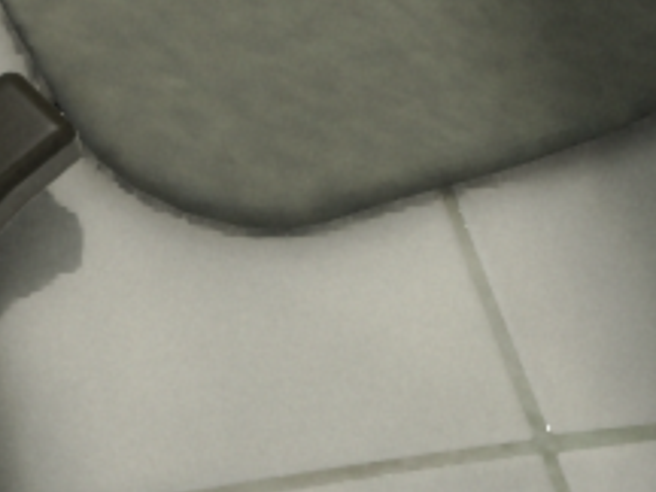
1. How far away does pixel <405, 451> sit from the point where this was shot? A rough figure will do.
about 24 cm
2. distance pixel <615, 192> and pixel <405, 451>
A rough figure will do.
about 8 cm
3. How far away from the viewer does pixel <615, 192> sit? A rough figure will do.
about 29 cm
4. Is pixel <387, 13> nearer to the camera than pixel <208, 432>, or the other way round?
pixel <208, 432>
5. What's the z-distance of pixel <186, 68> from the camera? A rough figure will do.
about 27 cm
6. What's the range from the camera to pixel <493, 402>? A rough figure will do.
about 25 cm
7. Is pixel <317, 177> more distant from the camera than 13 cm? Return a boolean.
true
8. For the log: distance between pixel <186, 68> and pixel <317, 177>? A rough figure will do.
about 3 cm
